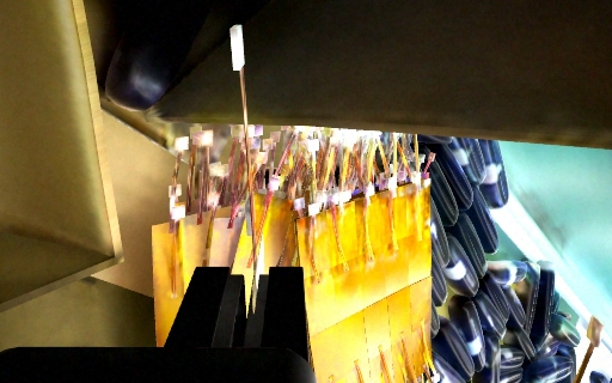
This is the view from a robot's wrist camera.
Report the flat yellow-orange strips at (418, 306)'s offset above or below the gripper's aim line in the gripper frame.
The TCP, moving up or down in the end effector's frame to center on the flat yellow-orange strips at (418, 306), needs to go 16.7 cm down.
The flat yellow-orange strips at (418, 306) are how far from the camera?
The scene depth at the flat yellow-orange strips at (418, 306) is 39.0 cm.
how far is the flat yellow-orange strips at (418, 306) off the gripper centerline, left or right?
I need to move sideways to line up with the flat yellow-orange strips at (418, 306), and the move is 9.1 cm right.
